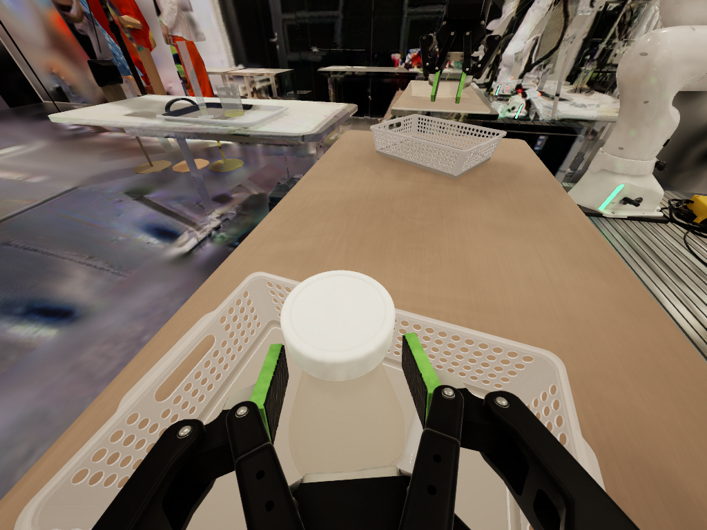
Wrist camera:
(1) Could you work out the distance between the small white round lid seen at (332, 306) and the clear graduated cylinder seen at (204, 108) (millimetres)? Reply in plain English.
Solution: Straight-line distance, the small white round lid seen at (332, 306) to the clear graduated cylinder seen at (204, 108): 1356 mm.
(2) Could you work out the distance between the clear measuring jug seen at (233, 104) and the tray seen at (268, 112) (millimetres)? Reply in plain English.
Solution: Straight-line distance, the clear measuring jug seen at (233, 104) to the tray seen at (268, 112): 159 mm.
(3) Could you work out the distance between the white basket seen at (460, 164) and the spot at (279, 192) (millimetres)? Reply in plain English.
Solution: Straight-line distance, the white basket seen at (460, 164) to the spot at (279, 192): 792 mm.
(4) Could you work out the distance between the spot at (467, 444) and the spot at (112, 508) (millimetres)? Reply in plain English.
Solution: Straight-line distance, the spot at (467, 444) to the spot at (112, 508): 115 mm.
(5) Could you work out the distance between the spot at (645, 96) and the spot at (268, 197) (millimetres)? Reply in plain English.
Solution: Straight-line distance, the spot at (645, 96) to the spot at (268, 197): 1150 mm.
